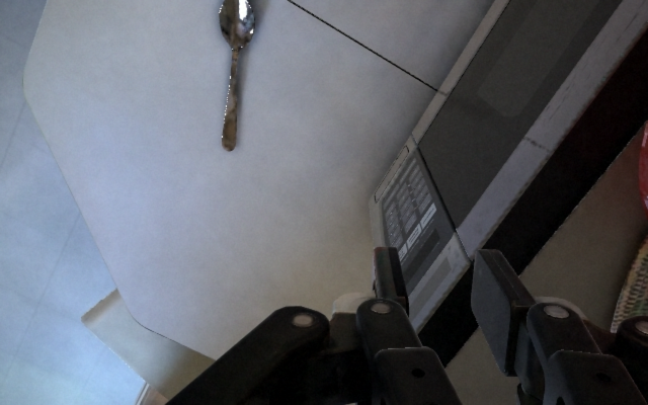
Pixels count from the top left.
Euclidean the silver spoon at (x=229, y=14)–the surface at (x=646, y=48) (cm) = 38.6
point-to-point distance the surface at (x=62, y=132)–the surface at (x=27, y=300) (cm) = 118.0
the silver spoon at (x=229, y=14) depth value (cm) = 52.0
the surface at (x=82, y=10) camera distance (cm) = 53.4
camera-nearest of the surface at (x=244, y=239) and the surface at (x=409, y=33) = surface at (x=409, y=33)
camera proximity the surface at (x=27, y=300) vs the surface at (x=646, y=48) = surface at (x=646, y=48)
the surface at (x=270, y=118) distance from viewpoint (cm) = 57.2
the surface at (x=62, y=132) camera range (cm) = 58.5
